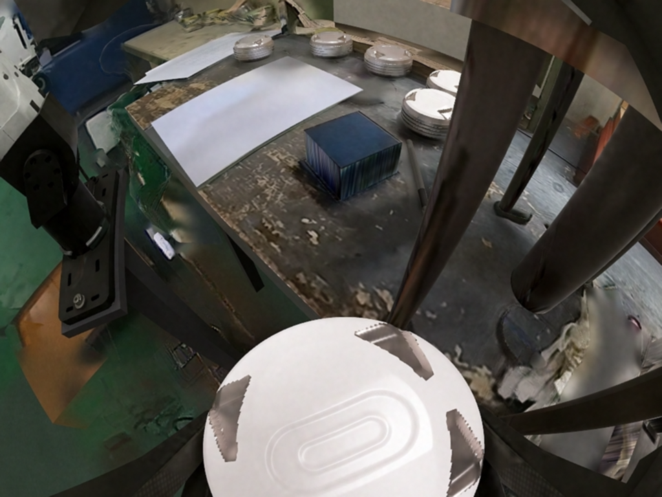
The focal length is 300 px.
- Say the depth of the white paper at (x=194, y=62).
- ~54.3 cm
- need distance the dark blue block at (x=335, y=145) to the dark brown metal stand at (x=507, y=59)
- ~23.3 cm
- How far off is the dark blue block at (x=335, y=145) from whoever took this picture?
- ~27.5 cm
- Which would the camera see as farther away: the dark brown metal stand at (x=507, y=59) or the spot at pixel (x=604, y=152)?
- the spot at pixel (x=604, y=152)
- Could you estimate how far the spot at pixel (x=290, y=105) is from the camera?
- ~39.0 cm
